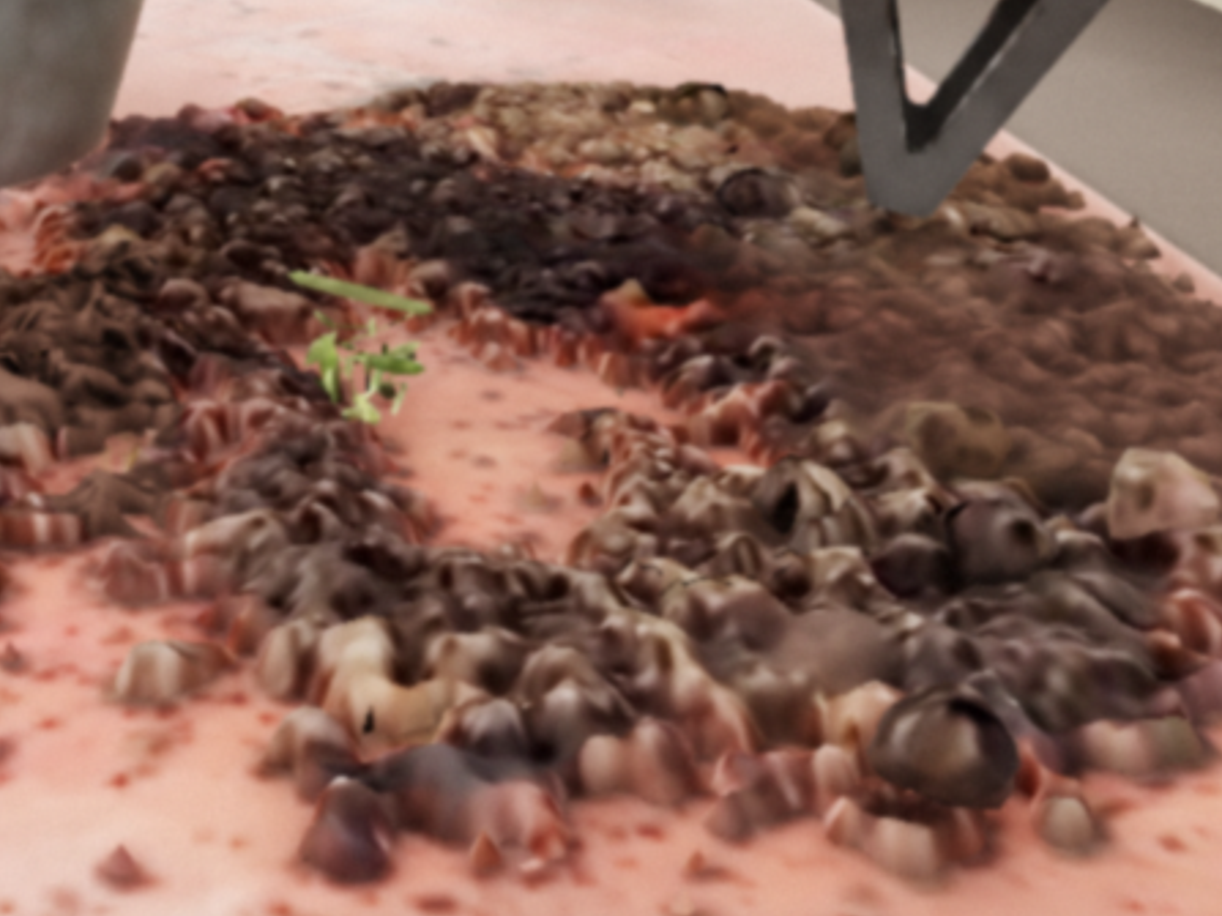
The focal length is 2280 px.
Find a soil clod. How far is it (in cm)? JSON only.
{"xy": [980, 758], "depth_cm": 28.9}
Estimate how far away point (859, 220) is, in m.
0.543
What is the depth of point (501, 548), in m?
0.364
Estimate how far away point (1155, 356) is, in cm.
48.0
